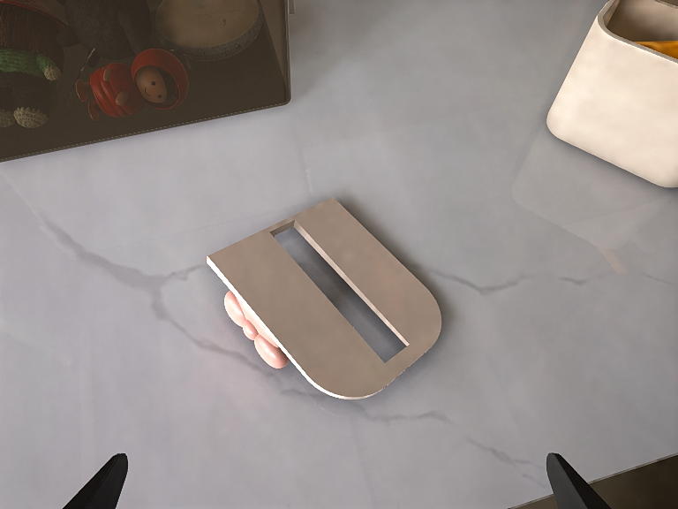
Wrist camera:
the depth at the slotted plate near 336,354? Answer in cm.

Estimated at 30.4 cm.

How distant is the point at 298,238 from the slotted plate near 336,354? Answer in cm.

I'd say 11.0 cm.

Depth-wise, which is further back, the point at 316,269 or the point at 336,349?

The point at 316,269 is deeper.

Depth estimate for the point at 36,447, please. Answer in cm.

Looks like 30.8 cm.

From the camera's viewpoint, is the point at 449,11 closer in than the point at 521,324? Return a boolean.

false

The point at 551,326 to the point at 521,324, how far? Answer in cm.

The distance is about 2.1 cm.

Find out if the point at 551,326 is farther than 45 cm from the camera
Return a boolean.

false

How far is the point at 298,238 from me, looking through this camera? Answer in cm.

It's about 37.9 cm away.

